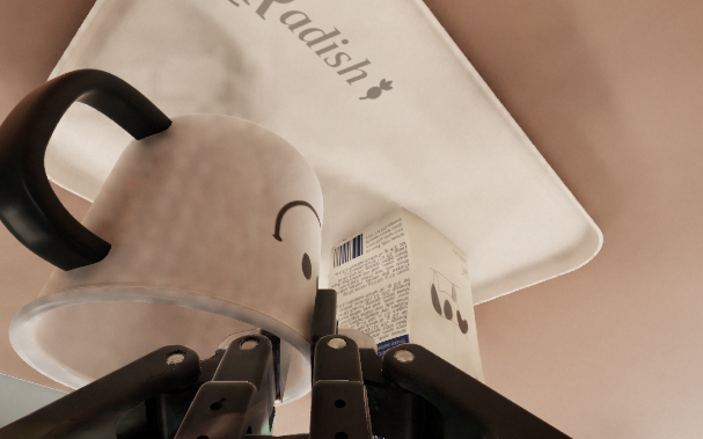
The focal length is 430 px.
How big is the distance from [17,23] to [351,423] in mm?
227

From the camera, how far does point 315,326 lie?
0.134 metres

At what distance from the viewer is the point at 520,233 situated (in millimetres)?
291

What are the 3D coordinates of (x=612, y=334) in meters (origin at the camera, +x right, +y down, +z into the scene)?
(0.245, 0.107, 0.407)

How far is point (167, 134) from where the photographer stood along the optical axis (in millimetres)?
152

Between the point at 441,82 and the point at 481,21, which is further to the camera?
the point at 441,82

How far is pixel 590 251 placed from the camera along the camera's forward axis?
28.6 centimetres

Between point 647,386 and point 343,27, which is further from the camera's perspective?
point 647,386

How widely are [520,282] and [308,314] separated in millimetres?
226

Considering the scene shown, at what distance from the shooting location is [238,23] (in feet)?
0.606

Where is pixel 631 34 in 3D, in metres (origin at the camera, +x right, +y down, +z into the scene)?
(0.125, -0.082, 0.186)

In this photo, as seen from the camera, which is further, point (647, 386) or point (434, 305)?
point (647, 386)

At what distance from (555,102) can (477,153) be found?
0.151 feet

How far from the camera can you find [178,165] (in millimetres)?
140

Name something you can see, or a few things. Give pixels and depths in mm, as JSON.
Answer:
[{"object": "white cup", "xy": [224, 240], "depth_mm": 126}]

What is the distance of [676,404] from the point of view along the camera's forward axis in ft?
1.796

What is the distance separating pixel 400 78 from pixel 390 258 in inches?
4.21

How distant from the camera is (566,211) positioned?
27.2 cm
